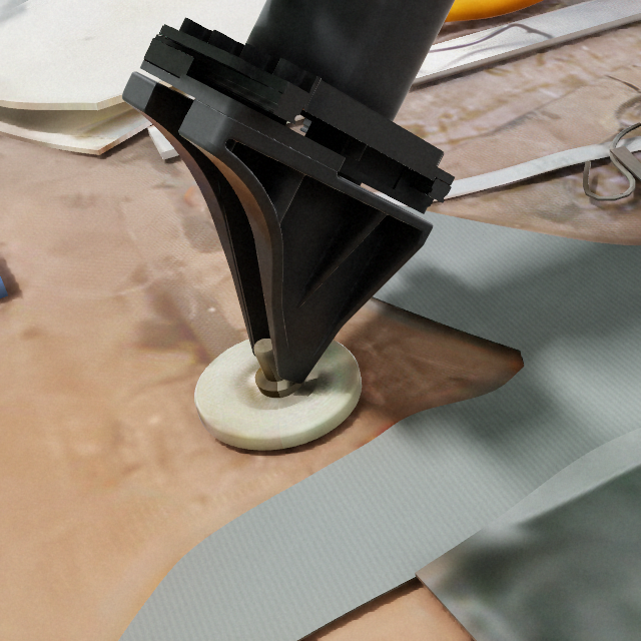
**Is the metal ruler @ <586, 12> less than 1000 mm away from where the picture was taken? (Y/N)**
Y

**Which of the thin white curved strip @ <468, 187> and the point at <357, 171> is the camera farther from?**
the thin white curved strip @ <468, 187>

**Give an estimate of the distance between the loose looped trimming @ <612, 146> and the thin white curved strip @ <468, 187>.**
about 75 mm

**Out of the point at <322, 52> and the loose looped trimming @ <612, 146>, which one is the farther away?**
the loose looped trimming @ <612, 146>

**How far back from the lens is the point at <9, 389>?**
about 429 mm

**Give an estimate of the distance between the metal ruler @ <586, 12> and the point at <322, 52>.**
about 397 mm

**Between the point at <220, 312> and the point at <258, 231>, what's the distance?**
about 118 mm

